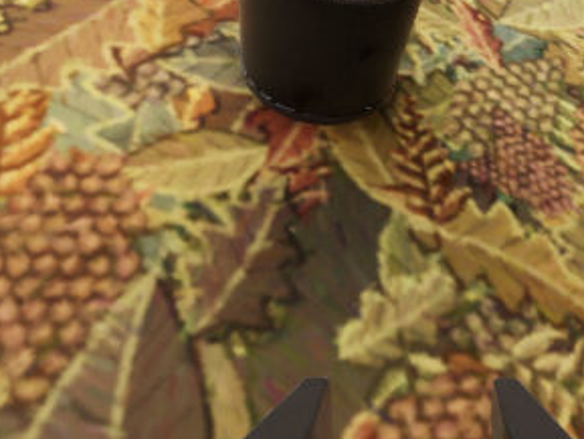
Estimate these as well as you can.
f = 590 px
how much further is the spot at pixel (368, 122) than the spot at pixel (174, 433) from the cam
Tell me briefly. 0.068 meters more distance.
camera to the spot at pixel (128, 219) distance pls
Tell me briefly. 0.254 meters, roughly.
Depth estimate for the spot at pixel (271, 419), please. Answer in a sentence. It's roughly 0.093 meters from the lens.
